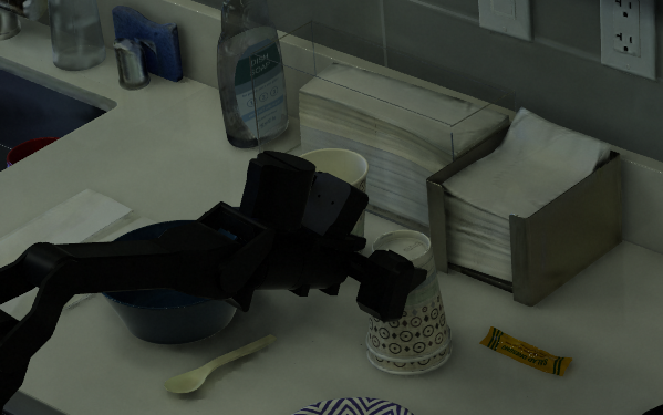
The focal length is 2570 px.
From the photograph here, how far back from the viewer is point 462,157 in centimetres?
277.1

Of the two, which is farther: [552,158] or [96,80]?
[96,80]

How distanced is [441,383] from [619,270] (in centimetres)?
27.4

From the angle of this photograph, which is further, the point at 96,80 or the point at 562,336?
the point at 96,80

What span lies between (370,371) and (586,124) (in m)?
0.386

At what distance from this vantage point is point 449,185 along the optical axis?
275.2 cm

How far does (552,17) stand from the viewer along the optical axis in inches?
108.50

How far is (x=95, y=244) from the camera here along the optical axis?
2321 mm

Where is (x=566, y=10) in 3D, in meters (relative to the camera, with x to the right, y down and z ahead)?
(0.250, -0.210, 2.738)

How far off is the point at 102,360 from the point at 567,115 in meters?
0.574

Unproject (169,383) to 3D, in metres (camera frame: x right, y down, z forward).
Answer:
(-0.165, 0.180, 2.628)

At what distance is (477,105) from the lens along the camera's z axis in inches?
111.71

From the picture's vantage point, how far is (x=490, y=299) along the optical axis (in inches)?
107.38

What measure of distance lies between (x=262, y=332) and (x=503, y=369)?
0.267 metres

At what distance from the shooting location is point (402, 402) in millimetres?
2579

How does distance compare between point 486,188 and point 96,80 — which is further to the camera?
point 96,80

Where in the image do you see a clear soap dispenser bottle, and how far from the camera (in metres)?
(81, 11), 3.223 metres

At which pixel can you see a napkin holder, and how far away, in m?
[567,250], 2.724 m

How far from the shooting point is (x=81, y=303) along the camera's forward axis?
278.7cm
